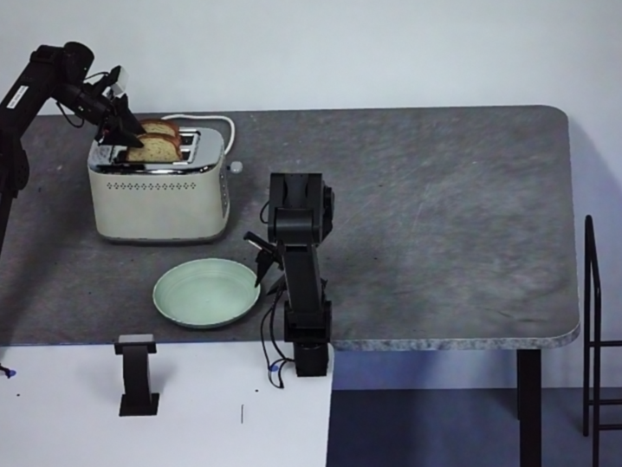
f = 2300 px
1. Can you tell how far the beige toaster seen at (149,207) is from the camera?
14.1 feet
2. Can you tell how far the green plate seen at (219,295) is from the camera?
13.9 feet
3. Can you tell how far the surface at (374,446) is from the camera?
16.4 feet
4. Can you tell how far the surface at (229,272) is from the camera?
14.0 feet
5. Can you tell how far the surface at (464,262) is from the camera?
14.0 feet
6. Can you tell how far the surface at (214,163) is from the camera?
14.0 feet
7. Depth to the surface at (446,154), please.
15.0 feet
